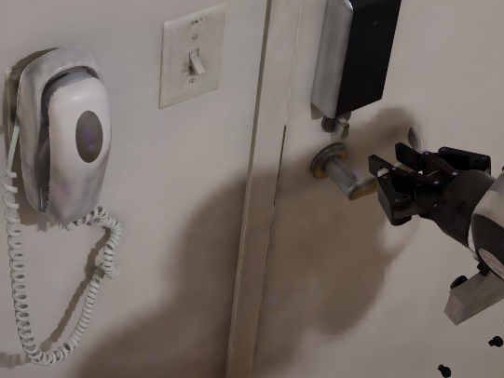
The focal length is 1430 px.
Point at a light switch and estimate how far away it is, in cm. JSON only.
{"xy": [192, 42], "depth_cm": 136.9}
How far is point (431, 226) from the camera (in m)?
1.934
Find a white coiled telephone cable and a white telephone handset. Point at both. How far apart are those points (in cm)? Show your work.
White coiled telephone cable: at (113, 273), depth ≈ 148.3 cm
White telephone handset: at (79, 188), depth ≈ 128.6 cm
Gap across the image ≈ 9.9 cm
Depth gap = 148.3 − 128.6 = 19.7 cm
Distance = √(gap across the image² + depth gap²) = √(9.9² + 19.7²) = 22.0 cm
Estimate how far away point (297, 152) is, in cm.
161.9
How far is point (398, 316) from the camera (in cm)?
205.8
